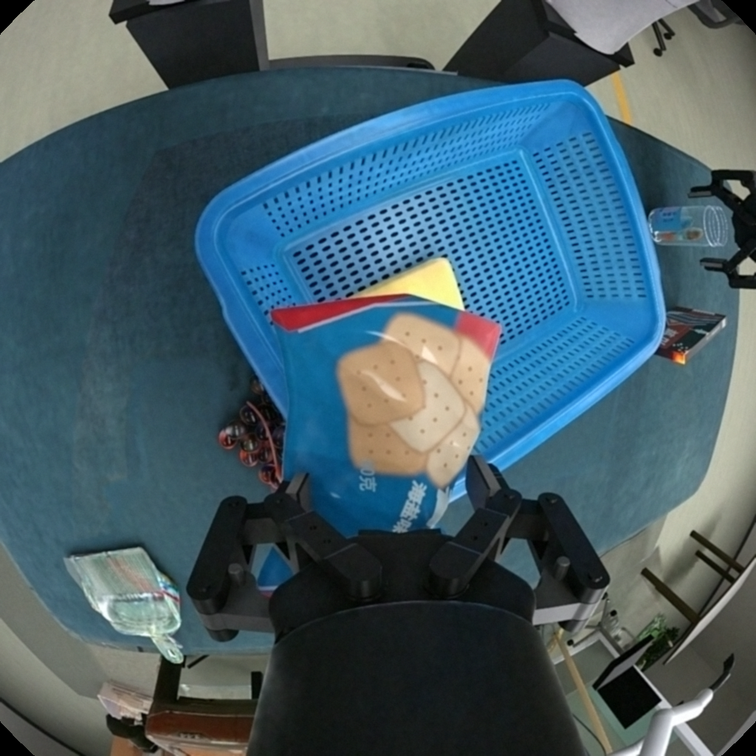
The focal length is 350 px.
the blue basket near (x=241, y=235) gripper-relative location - Left 9.9 centimetres; up 13.4 centimetres; forward 5.9 centimetres.
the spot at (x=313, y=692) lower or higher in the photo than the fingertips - Lower.
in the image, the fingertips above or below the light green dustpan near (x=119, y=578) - Above.
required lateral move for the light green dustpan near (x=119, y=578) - Left.
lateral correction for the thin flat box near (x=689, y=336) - Right.
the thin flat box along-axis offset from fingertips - 15.1 centimetres.
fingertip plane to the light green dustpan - 5.7 centimetres.
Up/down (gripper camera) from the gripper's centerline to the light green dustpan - Down.
